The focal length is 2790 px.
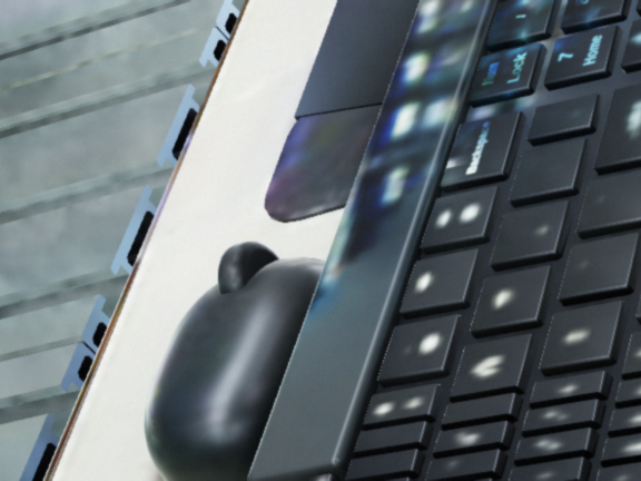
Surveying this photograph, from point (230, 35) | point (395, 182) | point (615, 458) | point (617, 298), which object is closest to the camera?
point (615, 458)

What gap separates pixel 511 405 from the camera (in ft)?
1.721

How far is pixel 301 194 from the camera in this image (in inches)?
25.60

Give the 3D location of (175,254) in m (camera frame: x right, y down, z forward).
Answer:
(-0.034, 0.003, 0.660)

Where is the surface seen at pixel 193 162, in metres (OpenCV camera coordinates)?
(-0.031, -0.019, 0.689)

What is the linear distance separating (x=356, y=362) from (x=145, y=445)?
73 mm

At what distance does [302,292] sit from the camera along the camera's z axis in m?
0.586

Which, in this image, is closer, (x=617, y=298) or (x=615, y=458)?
(x=615, y=458)

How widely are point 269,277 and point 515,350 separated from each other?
74 millimetres

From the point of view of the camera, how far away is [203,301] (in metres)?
0.595

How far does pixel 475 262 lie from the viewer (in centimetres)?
56.4

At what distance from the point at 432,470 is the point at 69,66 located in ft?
0.904

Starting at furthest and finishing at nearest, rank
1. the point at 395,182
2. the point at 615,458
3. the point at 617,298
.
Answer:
1. the point at 395,182
2. the point at 617,298
3. the point at 615,458

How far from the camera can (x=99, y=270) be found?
67.7cm

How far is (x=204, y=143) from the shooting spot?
69.3cm

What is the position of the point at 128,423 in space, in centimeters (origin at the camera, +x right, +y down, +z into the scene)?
(-4.2, 4.1, 61.7)

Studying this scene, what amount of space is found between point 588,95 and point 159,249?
0.125 metres

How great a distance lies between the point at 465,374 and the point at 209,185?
0.504ft

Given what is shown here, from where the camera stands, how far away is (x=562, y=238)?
55.7cm

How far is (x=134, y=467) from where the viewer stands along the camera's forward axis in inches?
23.78

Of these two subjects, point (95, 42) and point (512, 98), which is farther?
point (95, 42)

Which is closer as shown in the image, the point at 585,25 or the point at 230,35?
the point at 585,25

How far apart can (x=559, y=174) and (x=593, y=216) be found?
19 millimetres
